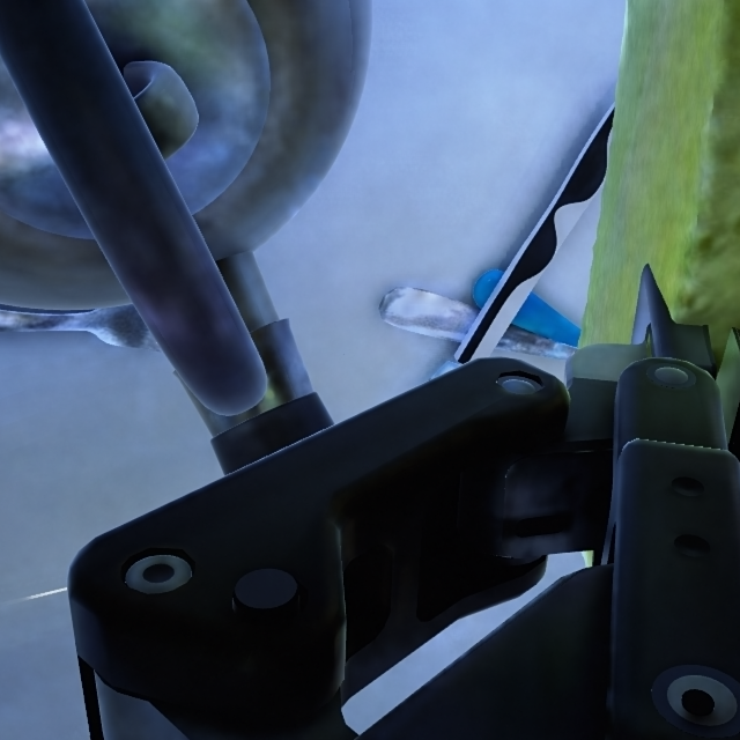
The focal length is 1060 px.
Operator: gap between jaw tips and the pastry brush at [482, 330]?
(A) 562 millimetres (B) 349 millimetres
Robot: (B) 349 millimetres
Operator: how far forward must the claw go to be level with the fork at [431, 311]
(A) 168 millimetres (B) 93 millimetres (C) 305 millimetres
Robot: (C) 305 millimetres
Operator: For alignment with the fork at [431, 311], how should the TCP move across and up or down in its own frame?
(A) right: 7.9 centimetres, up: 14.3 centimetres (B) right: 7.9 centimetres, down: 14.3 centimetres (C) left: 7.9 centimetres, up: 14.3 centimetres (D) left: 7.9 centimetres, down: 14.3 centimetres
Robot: (D) left: 7.9 centimetres, down: 14.3 centimetres
